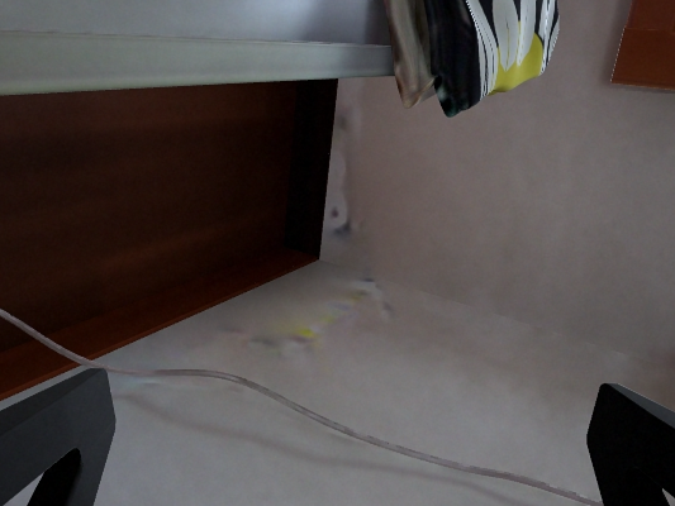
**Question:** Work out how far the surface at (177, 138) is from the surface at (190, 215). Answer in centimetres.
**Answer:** ~18.3 centimetres

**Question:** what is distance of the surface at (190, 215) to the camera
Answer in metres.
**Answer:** ~1.338 metres

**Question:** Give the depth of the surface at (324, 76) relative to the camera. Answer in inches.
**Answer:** ~11.9 inches

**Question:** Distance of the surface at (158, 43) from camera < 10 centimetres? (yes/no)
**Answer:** no

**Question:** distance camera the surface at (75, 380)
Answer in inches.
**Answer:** ~3.9 inches

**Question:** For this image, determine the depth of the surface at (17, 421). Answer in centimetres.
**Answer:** ~8.0 centimetres

